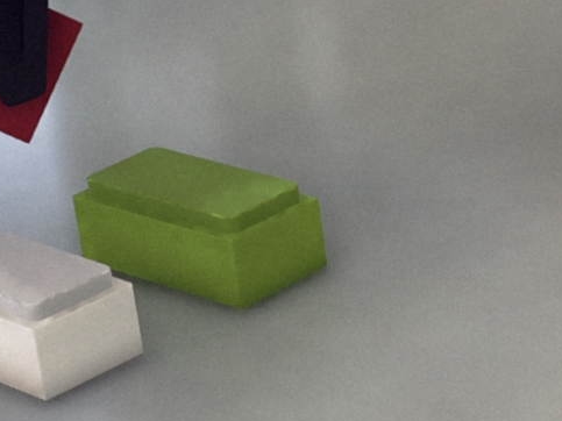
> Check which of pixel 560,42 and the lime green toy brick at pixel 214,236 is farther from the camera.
pixel 560,42
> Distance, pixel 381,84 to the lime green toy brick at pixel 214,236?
16 centimetres
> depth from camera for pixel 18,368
68 centimetres
